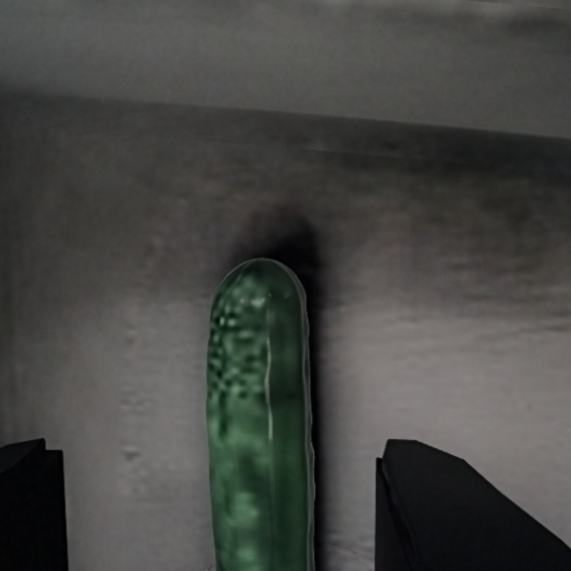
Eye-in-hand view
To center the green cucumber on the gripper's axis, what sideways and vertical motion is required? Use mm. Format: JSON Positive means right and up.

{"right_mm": 4, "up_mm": 20}

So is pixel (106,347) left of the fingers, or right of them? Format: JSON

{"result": "left"}

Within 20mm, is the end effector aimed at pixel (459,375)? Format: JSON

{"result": false}

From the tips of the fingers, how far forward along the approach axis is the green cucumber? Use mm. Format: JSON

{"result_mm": 23}

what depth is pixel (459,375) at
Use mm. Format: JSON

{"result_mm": 119}

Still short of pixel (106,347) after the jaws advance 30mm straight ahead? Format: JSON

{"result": true}

